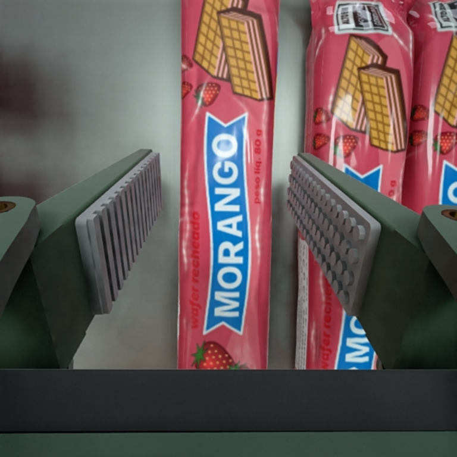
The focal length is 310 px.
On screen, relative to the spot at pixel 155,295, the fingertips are higher.
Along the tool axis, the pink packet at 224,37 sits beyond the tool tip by 2cm.
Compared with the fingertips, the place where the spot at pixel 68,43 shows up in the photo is higher.
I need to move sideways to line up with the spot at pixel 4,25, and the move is 10cm left.
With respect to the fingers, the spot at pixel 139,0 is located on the left.
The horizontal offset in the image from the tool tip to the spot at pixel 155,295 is 4cm left.
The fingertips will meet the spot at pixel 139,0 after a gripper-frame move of 4cm left, 7cm up and 6cm forward.
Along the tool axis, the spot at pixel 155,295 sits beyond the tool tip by 1cm.
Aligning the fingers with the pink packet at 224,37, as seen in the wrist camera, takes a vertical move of 5cm up.
